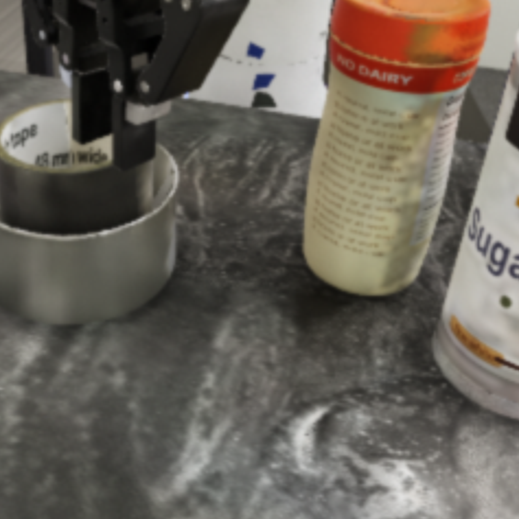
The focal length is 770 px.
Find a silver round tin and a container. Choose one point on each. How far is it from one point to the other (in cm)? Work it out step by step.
Silver round tin: at (68, 268), depth: about 39.2 cm
Container: at (410, 86), depth: about 36.7 cm
Difference in the image plane: about 18.8 cm
Depth difference = 39.2 - 36.7 = 2.5 cm
Total distance = sqrt(difference in the image plane^2 + depth difference^2) = sqrt(18.8^2 + 2.5^2) = 19.0 cm
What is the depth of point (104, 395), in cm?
37.6
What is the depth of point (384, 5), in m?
0.365
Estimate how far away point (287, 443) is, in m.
0.355
